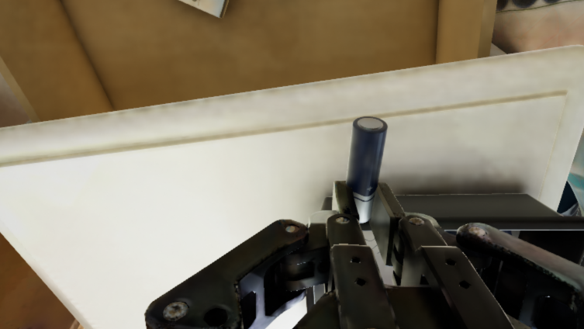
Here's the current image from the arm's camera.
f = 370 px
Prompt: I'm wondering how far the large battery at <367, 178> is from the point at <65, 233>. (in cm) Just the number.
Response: 27.7

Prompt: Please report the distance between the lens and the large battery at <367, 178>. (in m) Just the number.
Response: 0.154

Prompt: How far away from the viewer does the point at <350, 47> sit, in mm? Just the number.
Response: 379

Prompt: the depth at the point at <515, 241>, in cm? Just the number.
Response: 11.6

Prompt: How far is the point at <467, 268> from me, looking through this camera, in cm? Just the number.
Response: 9.6

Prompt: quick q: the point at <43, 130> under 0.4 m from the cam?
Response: Yes.

